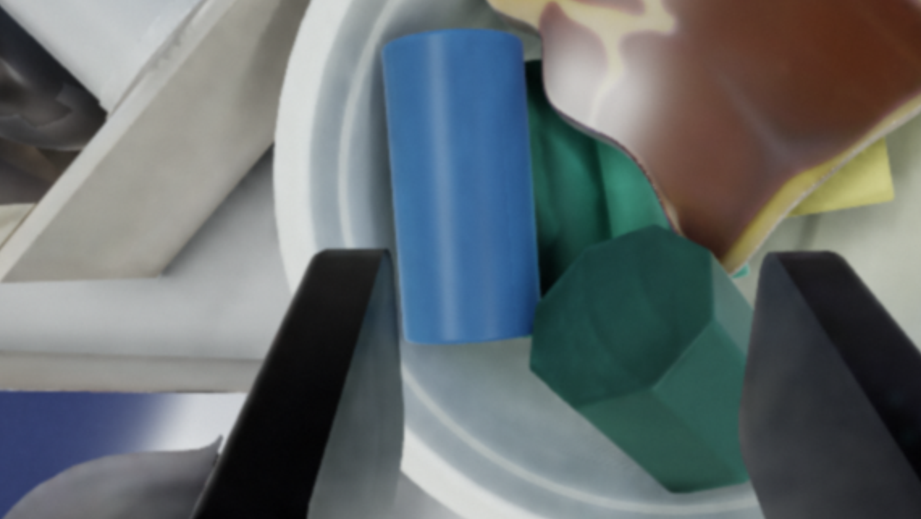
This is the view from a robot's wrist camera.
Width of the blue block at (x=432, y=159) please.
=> 28 mm.
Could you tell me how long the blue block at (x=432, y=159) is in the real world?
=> 60 mm.
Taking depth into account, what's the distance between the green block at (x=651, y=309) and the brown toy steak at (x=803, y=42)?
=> 61 mm.
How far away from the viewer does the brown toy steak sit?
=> 167 mm.
